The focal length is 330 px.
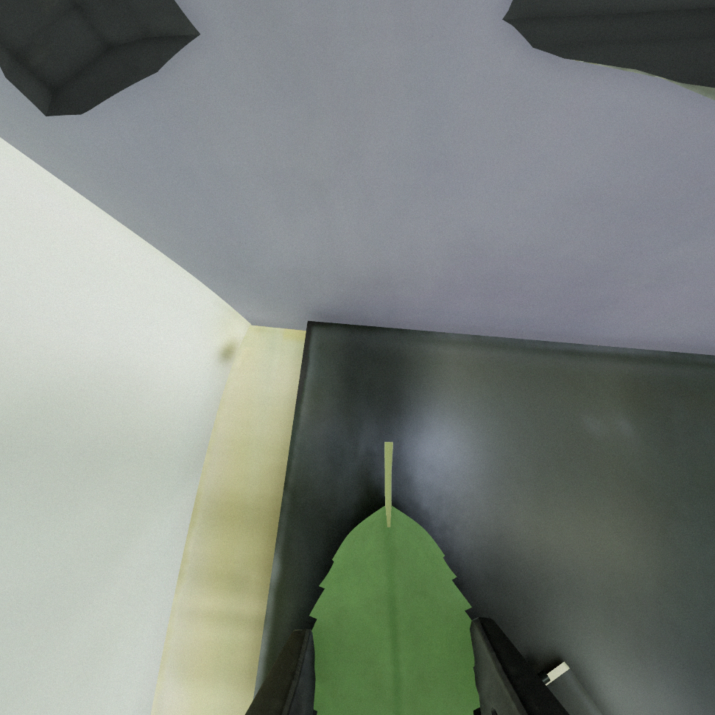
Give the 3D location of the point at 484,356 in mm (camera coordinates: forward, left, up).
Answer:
(114, -44, 1)

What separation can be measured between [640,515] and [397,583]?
81 millimetres

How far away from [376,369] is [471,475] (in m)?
0.046

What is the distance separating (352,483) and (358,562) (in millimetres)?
26

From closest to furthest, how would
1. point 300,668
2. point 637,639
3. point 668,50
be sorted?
point 668,50 < point 300,668 < point 637,639

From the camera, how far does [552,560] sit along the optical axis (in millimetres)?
99

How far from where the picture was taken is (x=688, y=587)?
96mm

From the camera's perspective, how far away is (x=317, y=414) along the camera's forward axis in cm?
11.2

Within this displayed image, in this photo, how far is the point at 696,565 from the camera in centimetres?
9.7

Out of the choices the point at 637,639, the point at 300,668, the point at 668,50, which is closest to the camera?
the point at 668,50

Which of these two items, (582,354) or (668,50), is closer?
(668,50)

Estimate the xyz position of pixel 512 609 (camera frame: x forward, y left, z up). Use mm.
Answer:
(97, -46, -74)

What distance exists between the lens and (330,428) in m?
0.111

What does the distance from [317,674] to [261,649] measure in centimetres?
2.5

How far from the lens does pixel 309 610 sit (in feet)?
0.326

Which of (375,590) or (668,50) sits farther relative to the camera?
(375,590)

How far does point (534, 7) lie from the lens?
0.039ft

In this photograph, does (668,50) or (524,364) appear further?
(524,364)

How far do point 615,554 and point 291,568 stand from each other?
99 millimetres

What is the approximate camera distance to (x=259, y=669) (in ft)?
0.317

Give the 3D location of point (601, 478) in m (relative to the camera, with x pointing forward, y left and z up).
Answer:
(0.104, -0.078, -0.038)

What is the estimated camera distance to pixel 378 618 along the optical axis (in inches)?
3.17
